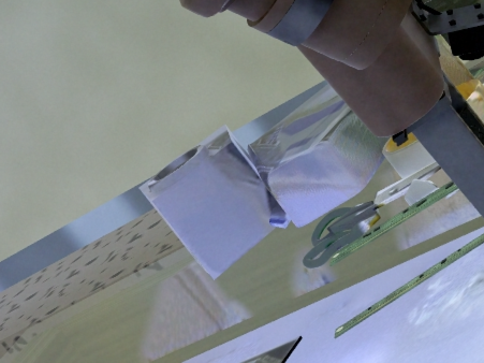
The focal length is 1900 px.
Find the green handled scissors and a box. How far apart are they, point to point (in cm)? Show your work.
Green handled scissors: at (332, 244), depth ≈ 126.7 cm
Box: at (226, 202), depth ≈ 143.0 cm
Offset in the image plane ≈ 8.3 cm
Depth offset = 143.0 - 126.7 = 16.3 cm
Distance = sqrt(offset in the image plane^2 + depth offset^2) = sqrt(8.3^2 + 16.3^2) = 18.3 cm
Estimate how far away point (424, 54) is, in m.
1.018
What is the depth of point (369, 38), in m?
0.740
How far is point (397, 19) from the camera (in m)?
0.736
